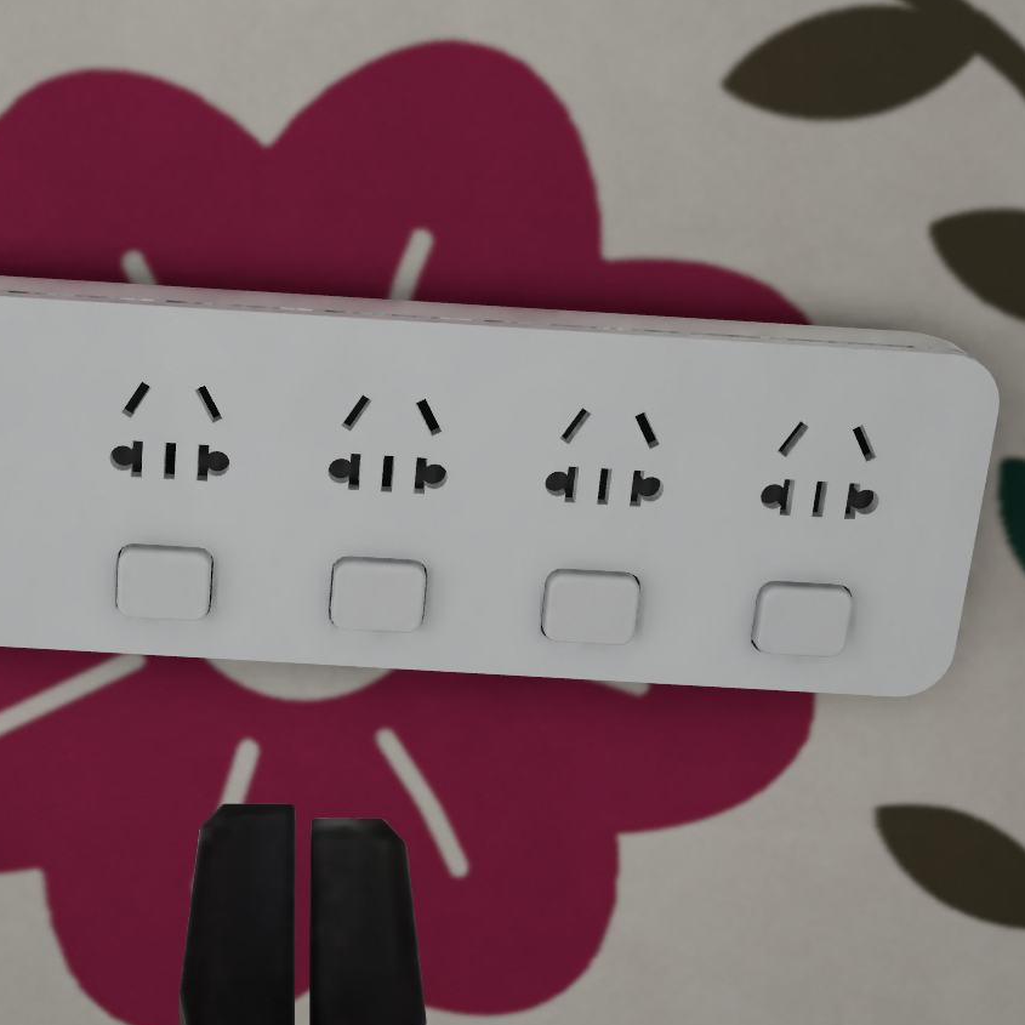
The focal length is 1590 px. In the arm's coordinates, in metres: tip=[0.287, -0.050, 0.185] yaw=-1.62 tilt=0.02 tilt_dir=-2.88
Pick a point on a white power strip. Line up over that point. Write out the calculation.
White power strip: at (364, 550)
Spot straight below the gripper: (291, 498)
Gap right in the picture ≈ 0.014 m
Gap up in the picture ≈ -0.010 m
Picture right, in the arm's axes = (cos(yaw), sin(yaw)) = (cos(-1.62), sin(-1.62)) = (-0.049, -0.999)
Picture up, in the arm's axes = (-sin(yaw), cos(yaw)) = (0.999, -0.049)
Move = gap right × picture right + gap up × picture up = 0.014 × (-0.049, -0.999) + (-0.010) × (0.999, -0.049) = (-0.011, -0.013) m
New position = tip + move = (0.287, -0.050) + (-0.011, -0.013) = (0.276, -0.063) m
Length of the move = √((-0.011)² + (-0.013)²) = 0.017 m
Lined up before moving (within 0.02 m)? 0.017 < 0.02, so yes
